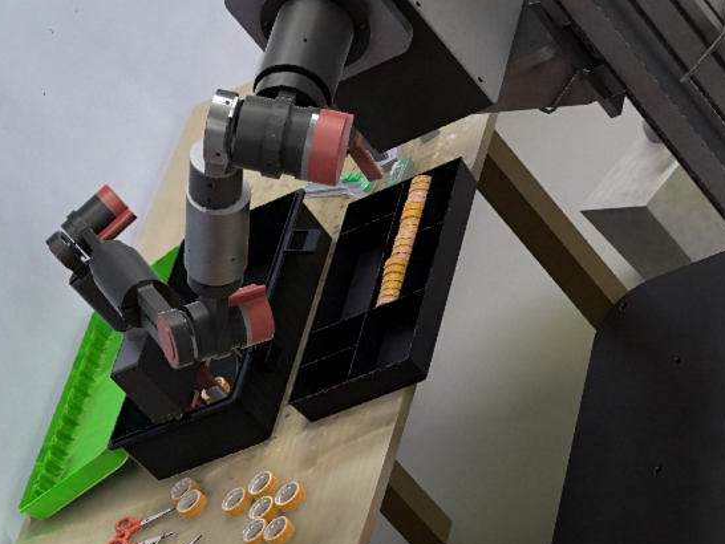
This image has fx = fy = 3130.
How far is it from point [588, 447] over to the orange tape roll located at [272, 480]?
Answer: about 0.49 metres
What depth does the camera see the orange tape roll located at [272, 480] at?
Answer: about 3.57 metres
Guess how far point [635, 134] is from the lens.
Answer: about 4.95 metres
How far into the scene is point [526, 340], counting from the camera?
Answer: about 4.73 metres
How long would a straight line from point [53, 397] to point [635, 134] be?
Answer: about 1.31 metres
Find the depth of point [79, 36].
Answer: about 4.29 metres
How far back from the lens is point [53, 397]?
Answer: about 4.01 metres
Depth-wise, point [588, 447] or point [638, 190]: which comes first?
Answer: point [588, 447]
